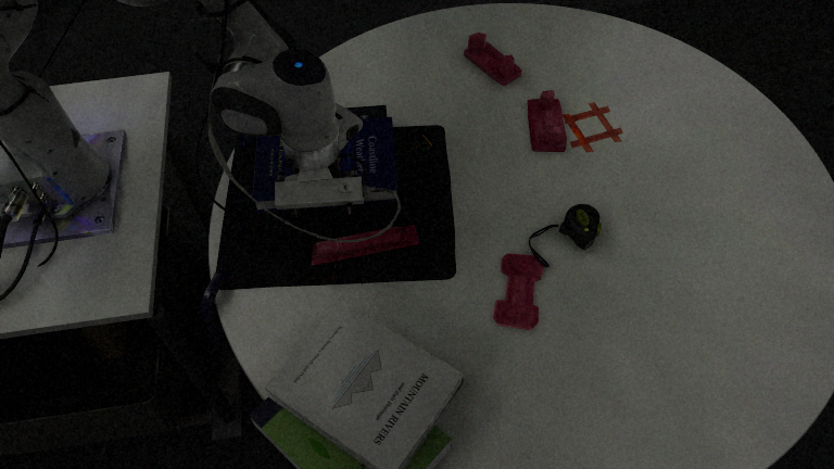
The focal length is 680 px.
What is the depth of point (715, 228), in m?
1.26
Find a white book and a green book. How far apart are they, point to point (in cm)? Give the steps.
White book: pixel (361, 379), depth: about 101.9 cm
Green book: pixel (302, 453), depth: about 99.6 cm
Difference across the image: about 13.3 cm
Depth difference = 101.9 - 99.6 = 2.3 cm
Distance = sqrt(difference across the image^2 + depth difference^2) = sqrt(13.3^2 + 2.3^2) = 13.5 cm
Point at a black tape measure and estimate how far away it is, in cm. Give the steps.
Position in the image: (588, 227)
Edge pixels: (567, 212), (598, 236)
Apparent span = sqrt((598 - 567)^2 + (236 - 212)^2) = 39 px
Actual span: about 7.1 cm
Depth = focal length * actual span / apparent span = 680 * 7.1 / 39 = 123.8 cm
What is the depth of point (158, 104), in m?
1.44
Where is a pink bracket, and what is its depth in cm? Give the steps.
Position in the image: (543, 122)
Edge pixels: (528, 124), (563, 120)
Apparent span = sqrt((563 - 528)^2 + (124 - 120)^2) = 35 px
Actual span: about 7.3 cm
Depth = focal length * actual span / apparent span = 680 * 7.3 / 35 = 141.8 cm
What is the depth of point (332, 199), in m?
1.03
